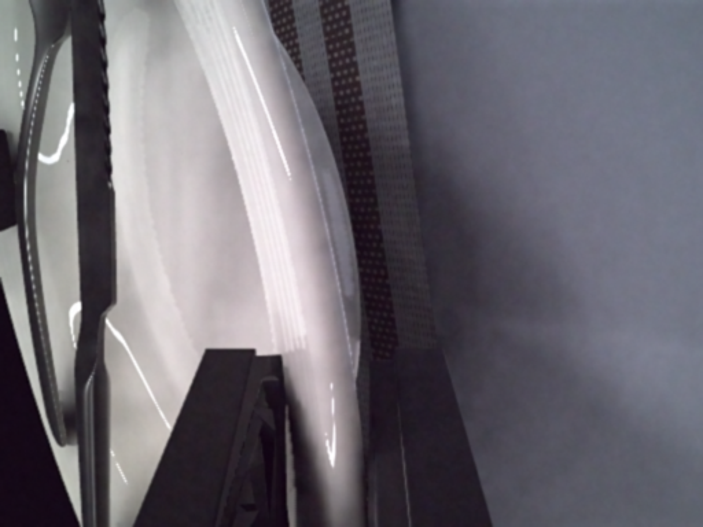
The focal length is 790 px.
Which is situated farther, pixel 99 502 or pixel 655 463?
pixel 99 502

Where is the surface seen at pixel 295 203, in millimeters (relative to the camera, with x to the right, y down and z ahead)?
(-5, -6, 76)

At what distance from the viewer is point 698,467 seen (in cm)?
11.4

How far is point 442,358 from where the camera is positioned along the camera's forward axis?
0.323 feet

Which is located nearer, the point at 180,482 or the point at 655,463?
the point at 180,482

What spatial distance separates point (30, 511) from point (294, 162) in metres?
1.25

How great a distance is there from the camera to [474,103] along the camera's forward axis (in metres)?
0.14

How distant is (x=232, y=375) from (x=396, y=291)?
2.97 inches

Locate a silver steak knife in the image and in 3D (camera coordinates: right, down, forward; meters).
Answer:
[98,242], at (-0.041, -0.003, 0.128)

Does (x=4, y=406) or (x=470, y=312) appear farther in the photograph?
(x=4, y=406)

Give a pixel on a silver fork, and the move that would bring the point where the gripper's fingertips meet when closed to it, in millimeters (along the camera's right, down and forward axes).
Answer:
(44, 11), offset (-57, -74, 49)

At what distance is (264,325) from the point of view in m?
0.15

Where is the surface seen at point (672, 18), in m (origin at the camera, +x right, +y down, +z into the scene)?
(0.041, -0.032, 0.102)

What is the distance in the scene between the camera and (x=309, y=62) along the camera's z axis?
0.573 feet

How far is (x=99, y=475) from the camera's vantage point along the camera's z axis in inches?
6.78

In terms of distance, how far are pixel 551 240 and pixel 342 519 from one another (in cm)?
6.4

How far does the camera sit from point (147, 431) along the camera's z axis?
0.22 meters

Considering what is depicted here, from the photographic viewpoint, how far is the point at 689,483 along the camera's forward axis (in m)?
0.12

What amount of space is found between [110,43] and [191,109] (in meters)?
0.05
